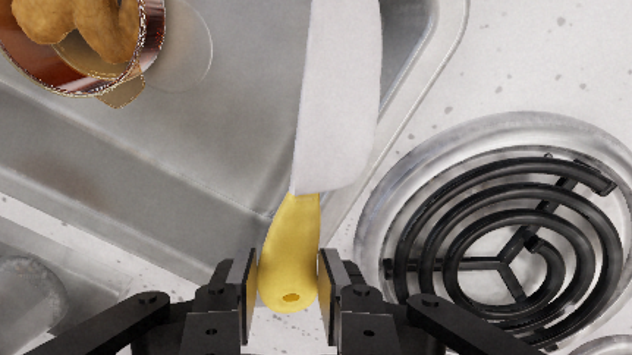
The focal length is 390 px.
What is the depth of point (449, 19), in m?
0.15
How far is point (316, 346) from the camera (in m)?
0.23
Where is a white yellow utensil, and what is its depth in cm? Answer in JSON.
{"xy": [289, 283], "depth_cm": 15.8}
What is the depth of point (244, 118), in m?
0.24
